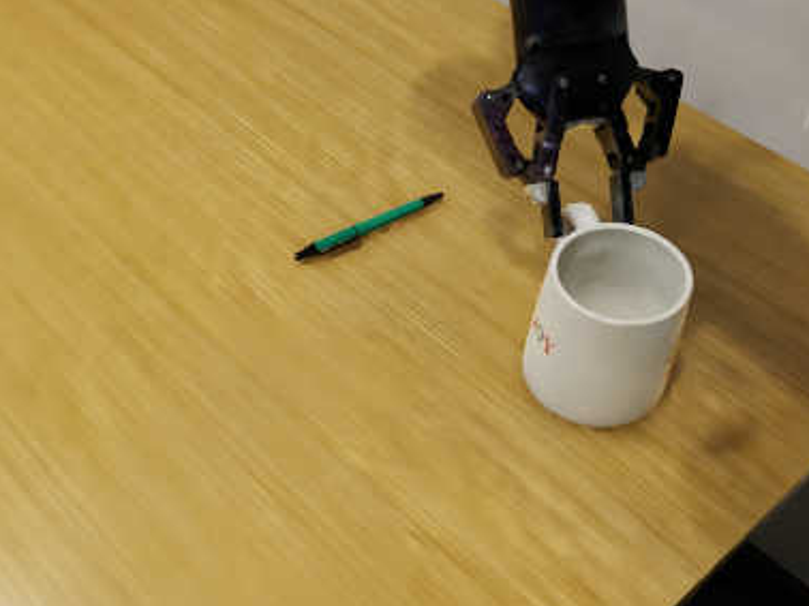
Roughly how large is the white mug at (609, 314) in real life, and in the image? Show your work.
True span ~ 13.6 cm
Edges: (580, 423), (634, 225)
Span in pixels = sqrt((634 - 580)**2 + (423 - 225)**2) = 205 px
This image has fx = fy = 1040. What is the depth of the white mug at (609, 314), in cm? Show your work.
Depth = focal length * true span / span in pixels = 1040 * 13.6 / 205 = 69.0 cm
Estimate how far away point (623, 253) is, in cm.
69.5
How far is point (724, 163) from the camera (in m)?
0.87
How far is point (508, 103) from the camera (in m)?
0.68
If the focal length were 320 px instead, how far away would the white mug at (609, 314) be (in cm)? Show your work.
Depth = focal length * true span / span in pixels = 320 * 13.6 / 205 = 21.2 cm
